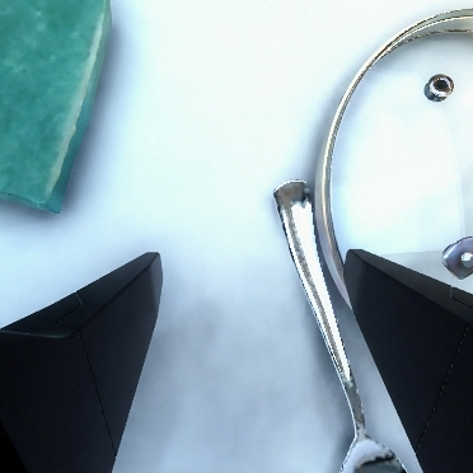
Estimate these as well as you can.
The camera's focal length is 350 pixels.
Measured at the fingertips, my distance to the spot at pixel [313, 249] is 5.0 centimeters.
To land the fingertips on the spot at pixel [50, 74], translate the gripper 6.7 centimeters left, 5.4 centimeters up and 3.5 centimeters forward.
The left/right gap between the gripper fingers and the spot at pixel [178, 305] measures 2.8 centimeters left.
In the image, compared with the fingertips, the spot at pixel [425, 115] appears higher.
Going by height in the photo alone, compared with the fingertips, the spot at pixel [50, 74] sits higher.
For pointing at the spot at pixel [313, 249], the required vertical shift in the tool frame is down.
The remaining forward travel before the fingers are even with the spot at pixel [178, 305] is 1.9 centimeters.
